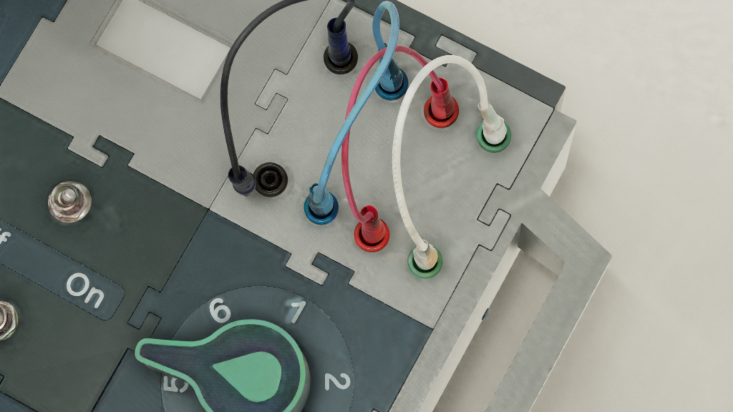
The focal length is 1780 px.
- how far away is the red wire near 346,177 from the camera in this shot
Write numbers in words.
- sixty-two centimetres
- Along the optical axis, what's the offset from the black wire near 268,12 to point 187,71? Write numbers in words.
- ten centimetres
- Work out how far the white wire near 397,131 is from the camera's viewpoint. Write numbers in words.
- sixty centimetres
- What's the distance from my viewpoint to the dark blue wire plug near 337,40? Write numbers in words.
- sixty-eight centimetres
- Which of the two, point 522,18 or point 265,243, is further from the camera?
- point 522,18
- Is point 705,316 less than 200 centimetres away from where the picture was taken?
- yes
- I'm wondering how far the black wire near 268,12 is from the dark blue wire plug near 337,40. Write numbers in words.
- seven centimetres
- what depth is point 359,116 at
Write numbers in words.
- seventy centimetres
